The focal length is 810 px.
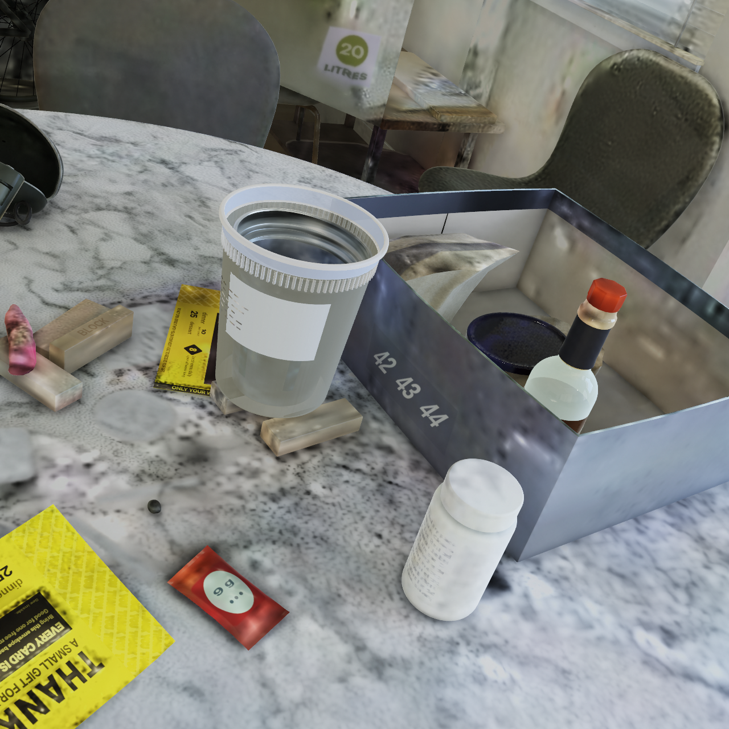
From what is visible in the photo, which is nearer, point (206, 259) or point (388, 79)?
point (206, 259)

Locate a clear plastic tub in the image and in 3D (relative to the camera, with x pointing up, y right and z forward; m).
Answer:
(285, 330), at (0.022, -0.053, 0.539)

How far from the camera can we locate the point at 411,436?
24.74 inches

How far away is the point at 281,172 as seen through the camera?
991mm

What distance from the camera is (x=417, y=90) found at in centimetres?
232.0

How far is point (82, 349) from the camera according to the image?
1.976ft

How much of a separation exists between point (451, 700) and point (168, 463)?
239 millimetres

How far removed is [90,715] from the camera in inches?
15.77

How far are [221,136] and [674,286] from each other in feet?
3.492

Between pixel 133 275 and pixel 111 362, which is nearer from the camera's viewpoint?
pixel 111 362

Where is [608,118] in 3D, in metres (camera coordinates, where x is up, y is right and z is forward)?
(0.577, 0.572, 1.906)

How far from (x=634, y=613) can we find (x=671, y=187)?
142.2 centimetres

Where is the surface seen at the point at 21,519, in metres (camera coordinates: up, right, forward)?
(-0.093, -0.205, 0.487)

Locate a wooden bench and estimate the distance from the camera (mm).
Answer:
(444, 103), 2277 mm

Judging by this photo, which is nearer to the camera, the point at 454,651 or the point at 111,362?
the point at 454,651

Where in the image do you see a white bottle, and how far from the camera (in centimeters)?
[450, 575], 47.4 centimeters

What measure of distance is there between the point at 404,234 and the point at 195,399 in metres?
0.257

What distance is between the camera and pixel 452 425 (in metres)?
0.579

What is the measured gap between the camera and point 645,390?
2.498ft

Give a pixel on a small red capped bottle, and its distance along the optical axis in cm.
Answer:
(564,397), 54.5 cm

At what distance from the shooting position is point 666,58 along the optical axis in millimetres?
1787
